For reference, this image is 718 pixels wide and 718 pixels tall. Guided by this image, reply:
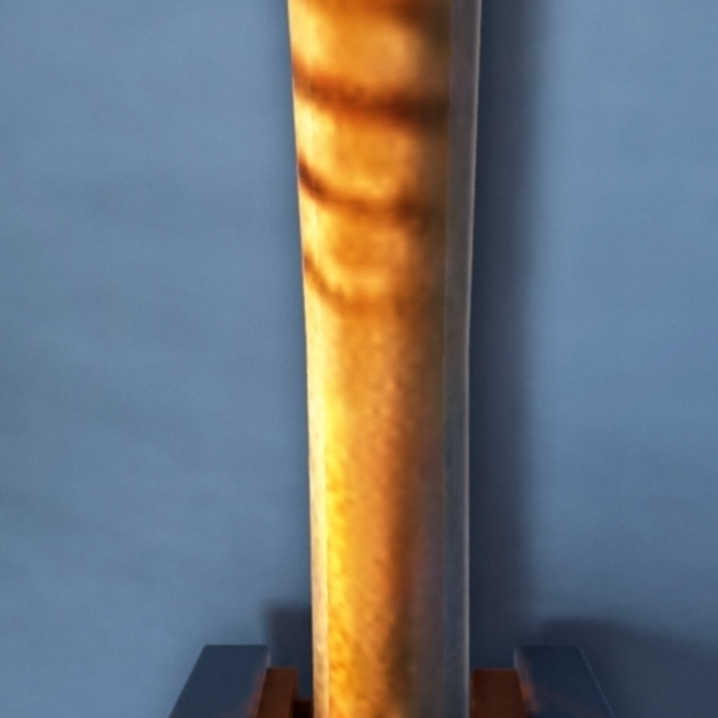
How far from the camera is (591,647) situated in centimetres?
8.2

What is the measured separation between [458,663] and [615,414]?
0.019 metres

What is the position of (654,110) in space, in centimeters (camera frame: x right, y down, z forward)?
(1.8, -1.5, 6.5)

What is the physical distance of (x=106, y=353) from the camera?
76 mm

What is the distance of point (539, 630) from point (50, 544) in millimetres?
36

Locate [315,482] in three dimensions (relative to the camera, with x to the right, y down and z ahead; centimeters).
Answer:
(-0.3, 0.7, 6.5)

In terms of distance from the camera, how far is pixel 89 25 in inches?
2.64

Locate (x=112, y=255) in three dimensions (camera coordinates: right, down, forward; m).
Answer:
(-0.016, -0.007, 0.073)

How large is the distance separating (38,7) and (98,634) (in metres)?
0.046

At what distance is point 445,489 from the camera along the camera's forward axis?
0.063 meters

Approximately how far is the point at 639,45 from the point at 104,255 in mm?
36

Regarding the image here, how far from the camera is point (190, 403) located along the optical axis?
77 mm

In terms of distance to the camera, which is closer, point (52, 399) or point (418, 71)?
point (418, 71)

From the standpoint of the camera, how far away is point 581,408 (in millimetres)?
74

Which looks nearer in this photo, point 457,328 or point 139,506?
point 457,328

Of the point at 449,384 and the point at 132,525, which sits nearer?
the point at 449,384

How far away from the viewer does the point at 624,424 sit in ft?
0.243

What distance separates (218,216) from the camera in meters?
0.071

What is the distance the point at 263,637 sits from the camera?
8.4 cm
